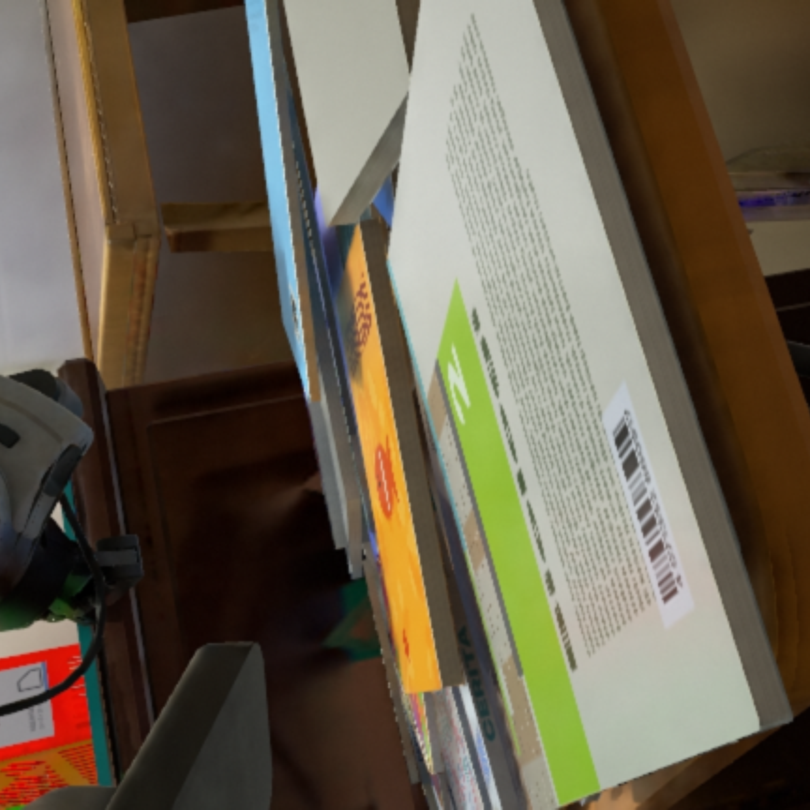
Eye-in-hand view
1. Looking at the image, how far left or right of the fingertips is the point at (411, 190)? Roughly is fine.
5 centimetres left
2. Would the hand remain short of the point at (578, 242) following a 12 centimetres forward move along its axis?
no
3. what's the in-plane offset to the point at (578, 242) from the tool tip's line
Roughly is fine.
1 centimetre left, 4 centimetres up
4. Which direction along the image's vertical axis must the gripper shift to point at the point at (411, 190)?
up
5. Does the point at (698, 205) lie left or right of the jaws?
right
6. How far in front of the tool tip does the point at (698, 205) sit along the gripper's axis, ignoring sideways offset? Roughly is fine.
roughly 11 centimetres
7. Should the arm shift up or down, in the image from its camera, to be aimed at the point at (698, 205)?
up
